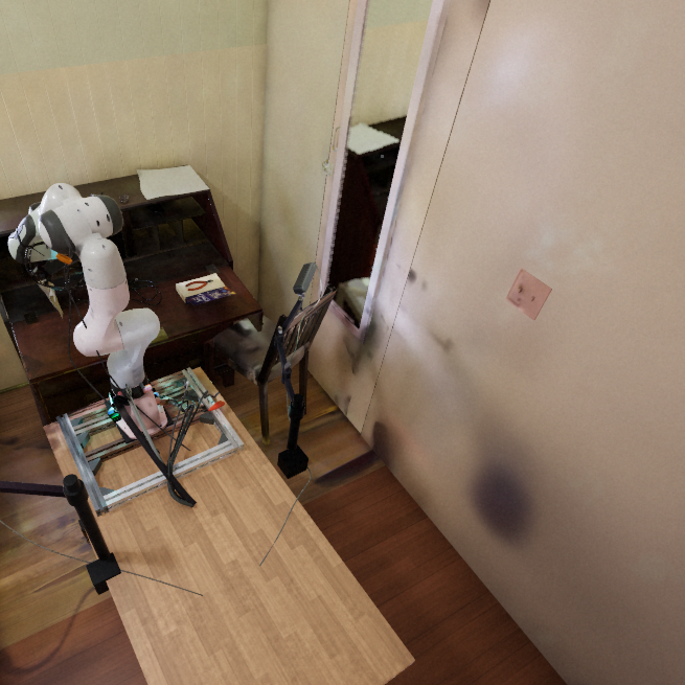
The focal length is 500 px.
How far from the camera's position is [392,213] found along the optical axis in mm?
2001

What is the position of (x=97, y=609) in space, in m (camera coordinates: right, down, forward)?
(-1.010, 1.101, 1.803)

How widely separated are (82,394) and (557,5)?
219.0cm

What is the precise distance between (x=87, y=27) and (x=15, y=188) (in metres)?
0.69

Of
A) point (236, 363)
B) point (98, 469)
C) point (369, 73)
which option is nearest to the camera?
point (98, 469)

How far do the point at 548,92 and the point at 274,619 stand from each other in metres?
1.52

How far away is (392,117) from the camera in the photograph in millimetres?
1877

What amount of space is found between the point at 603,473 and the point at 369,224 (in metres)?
1.21

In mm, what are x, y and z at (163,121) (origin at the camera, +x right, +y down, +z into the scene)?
(-836, -973, 2284)

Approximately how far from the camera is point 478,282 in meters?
1.79

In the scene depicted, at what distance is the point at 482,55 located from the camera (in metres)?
1.57

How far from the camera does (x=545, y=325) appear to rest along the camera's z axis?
1632 mm

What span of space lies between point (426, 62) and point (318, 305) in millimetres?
895

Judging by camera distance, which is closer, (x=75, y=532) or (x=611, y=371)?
(x=611, y=371)

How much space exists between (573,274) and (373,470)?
1417 millimetres

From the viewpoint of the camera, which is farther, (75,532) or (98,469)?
(75,532)

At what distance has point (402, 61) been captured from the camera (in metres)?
1.78

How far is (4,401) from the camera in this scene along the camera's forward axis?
8.129ft

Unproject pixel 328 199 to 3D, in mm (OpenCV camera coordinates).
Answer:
(-98, -611, 2346)

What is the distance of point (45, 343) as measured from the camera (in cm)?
177.4

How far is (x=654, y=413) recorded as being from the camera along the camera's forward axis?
144.3cm

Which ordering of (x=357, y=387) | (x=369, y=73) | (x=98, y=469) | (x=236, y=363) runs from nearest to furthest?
(x=98, y=469), (x=369, y=73), (x=236, y=363), (x=357, y=387)

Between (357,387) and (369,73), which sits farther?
(357,387)
